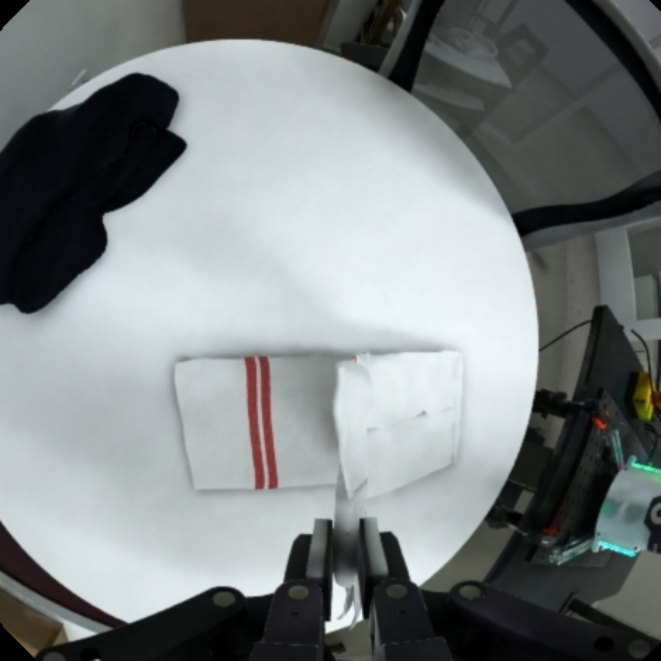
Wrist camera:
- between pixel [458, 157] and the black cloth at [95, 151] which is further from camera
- pixel [458, 157]
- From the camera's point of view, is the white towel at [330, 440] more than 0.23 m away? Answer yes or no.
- yes
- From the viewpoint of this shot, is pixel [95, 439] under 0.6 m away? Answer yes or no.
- yes
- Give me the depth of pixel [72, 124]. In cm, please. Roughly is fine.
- 22 cm
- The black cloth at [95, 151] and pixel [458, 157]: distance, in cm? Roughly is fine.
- 50 cm
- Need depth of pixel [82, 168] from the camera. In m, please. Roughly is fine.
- 0.23 m
